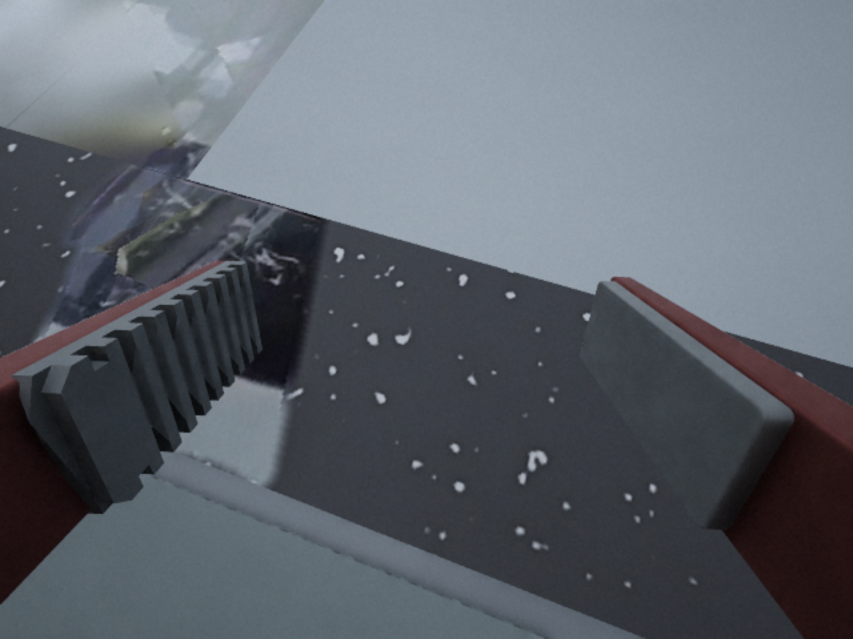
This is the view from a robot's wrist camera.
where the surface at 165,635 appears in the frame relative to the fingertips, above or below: below
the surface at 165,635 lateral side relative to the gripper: left
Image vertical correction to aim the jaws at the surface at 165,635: down
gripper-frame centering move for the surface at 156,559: 9.1 inches left, then 11.2 inches down
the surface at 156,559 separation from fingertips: 15.2 inches
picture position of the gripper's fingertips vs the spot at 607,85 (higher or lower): lower
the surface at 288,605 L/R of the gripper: left
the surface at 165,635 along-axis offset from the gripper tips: 3.1 inches
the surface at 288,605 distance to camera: 11.6 inches
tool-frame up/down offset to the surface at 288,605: 12.0 inches down
